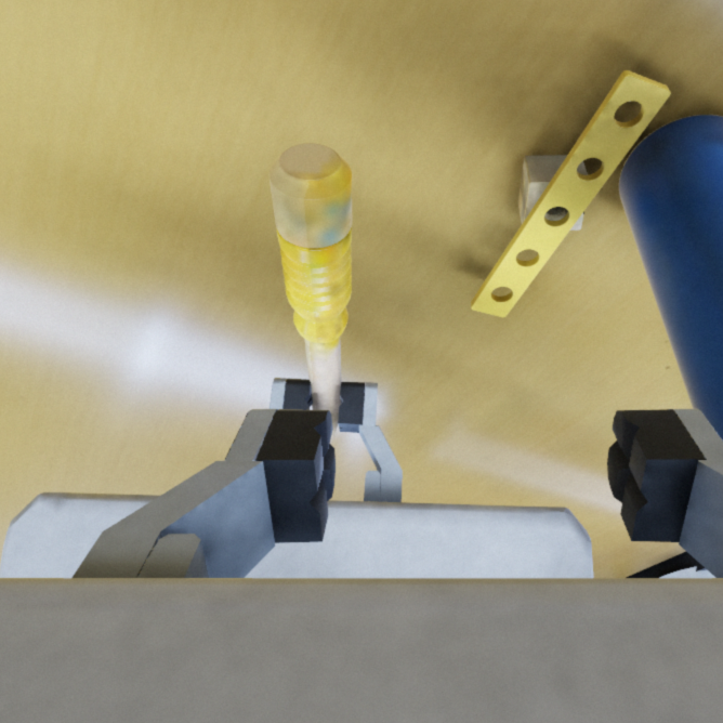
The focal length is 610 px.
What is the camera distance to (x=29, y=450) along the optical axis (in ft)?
1.896

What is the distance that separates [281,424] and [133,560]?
1.32 inches

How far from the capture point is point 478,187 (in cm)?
31.8

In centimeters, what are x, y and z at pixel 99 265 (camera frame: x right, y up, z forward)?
(-15.8, 6.0, 38.9)

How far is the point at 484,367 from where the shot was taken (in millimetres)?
438

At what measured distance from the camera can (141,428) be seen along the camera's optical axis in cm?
53.6

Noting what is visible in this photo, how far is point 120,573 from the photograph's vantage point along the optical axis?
3.18 inches

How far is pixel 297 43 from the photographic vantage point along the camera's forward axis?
0.268 metres

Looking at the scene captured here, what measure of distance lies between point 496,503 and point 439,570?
416 mm

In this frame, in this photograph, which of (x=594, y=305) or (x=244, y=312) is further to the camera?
(x=244, y=312)

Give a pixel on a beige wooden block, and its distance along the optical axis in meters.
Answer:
(536, 185), 0.285 meters

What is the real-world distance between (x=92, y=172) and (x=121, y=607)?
319 millimetres

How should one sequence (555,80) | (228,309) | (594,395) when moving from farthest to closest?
(594,395), (228,309), (555,80)

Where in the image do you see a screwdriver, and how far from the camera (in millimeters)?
[318, 215], 162 millimeters

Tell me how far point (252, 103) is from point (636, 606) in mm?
288

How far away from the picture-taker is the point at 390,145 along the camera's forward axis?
0.995ft

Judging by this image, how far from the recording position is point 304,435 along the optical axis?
10.6cm

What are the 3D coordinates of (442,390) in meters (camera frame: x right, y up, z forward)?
(0.063, -0.021, 0.464)

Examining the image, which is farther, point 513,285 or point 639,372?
point 639,372
